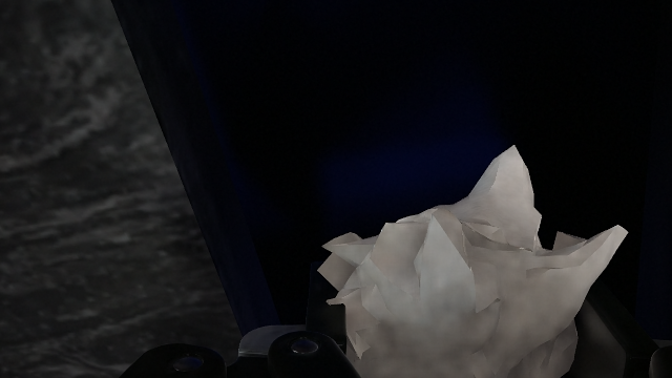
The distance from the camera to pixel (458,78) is 26.6 in.
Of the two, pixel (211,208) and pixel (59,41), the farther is pixel (211,208).
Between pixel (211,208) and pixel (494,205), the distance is 3.7 in.
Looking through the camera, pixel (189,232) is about 7.9 in away.
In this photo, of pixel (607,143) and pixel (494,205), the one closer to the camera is pixel (494,205).
